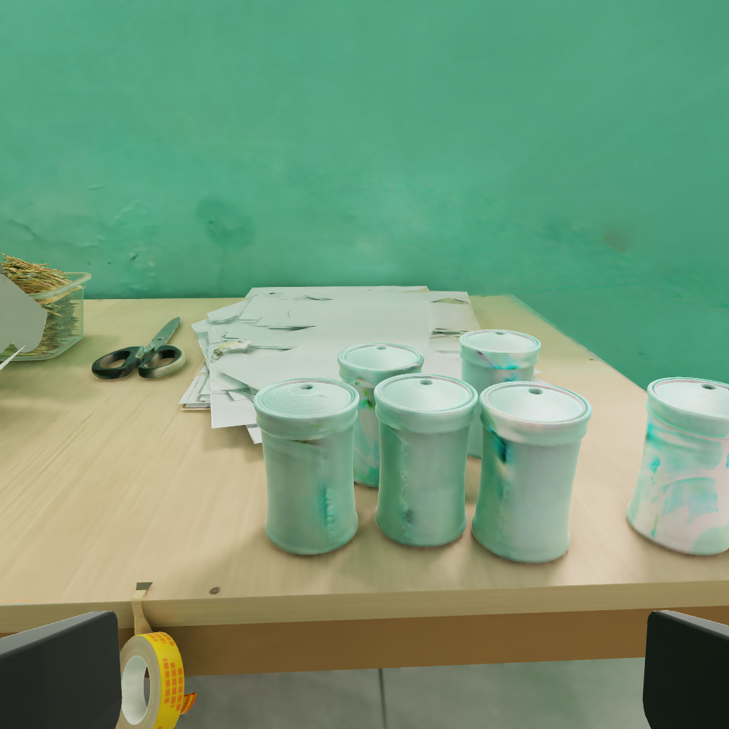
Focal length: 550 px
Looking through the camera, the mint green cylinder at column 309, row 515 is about 0.268m away.
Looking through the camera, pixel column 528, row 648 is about 0.277m away.
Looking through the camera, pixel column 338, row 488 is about 0.270m away.
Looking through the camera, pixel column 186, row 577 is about 0.261m away.
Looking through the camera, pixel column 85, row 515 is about 0.307m away.
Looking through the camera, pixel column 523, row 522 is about 0.263m away.
